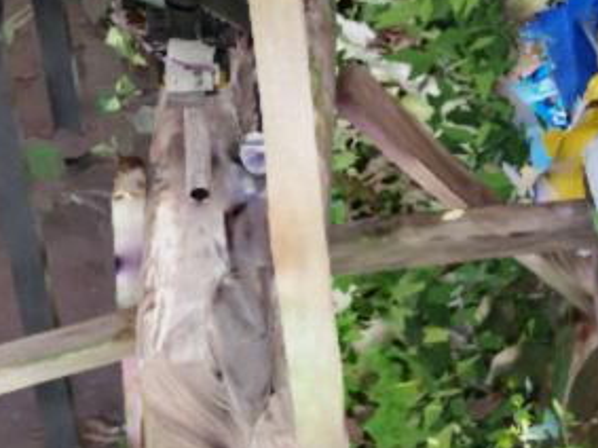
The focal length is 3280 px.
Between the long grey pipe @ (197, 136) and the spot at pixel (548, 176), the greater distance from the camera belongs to the spot at pixel (548, 176).
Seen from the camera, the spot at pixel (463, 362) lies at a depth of 4.3 m.
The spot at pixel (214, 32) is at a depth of 3.7 m.
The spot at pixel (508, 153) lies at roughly 4.8 m from the camera.
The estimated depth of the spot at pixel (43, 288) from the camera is 4.3 m.
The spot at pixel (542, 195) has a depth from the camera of 4.3 m.
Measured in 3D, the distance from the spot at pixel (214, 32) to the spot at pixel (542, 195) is 0.7 m.
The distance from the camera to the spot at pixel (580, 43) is 4.4 m.
